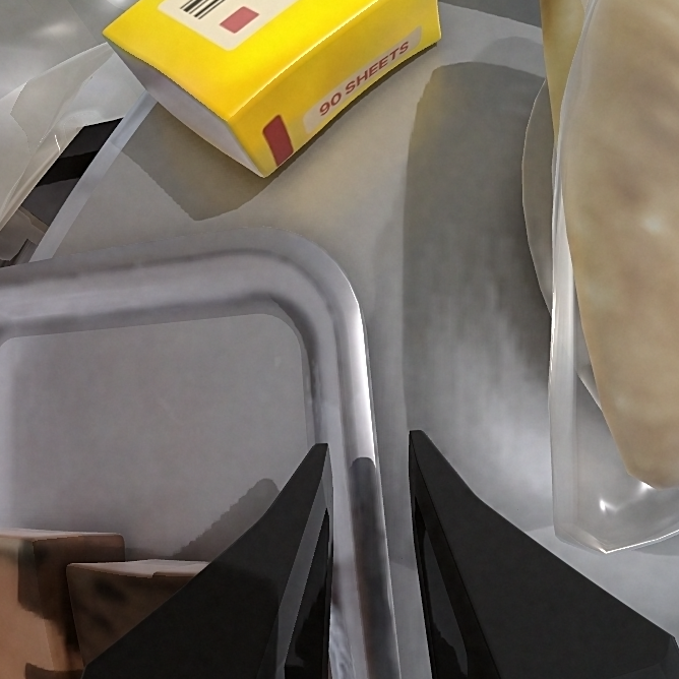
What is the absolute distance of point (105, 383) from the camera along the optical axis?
170 mm

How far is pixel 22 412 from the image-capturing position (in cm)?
17.3

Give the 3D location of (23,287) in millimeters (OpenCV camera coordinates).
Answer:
(-120, -16, 164)

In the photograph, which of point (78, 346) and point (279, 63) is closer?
point (279, 63)

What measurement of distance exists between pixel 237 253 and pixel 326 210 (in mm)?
44

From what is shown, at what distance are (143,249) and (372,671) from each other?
0.479 ft

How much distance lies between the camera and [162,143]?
0.649 ft

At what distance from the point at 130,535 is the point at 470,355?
5.23 inches

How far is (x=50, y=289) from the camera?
165mm

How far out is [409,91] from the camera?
18.5 centimetres

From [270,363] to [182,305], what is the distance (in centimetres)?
3.9

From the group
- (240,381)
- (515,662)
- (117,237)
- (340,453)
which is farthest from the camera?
(117,237)

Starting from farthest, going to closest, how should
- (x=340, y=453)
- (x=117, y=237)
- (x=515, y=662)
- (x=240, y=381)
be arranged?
1. (x=117, y=237)
2. (x=240, y=381)
3. (x=340, y=453)
4. (x=515, y=662)

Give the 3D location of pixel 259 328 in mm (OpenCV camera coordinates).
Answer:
(-27, -3, 166)

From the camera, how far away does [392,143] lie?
181 mm

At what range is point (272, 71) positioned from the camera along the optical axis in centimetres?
14.0

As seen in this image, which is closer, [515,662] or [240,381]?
[515,662]

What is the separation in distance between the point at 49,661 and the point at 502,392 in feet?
0.537

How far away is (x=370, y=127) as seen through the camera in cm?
18.4

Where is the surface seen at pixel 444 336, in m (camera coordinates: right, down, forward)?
(0.035, -0.001, 0.163)

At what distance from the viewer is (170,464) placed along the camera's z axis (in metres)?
0.161

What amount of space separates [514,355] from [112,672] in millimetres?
146

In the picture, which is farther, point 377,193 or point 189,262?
point 377,193
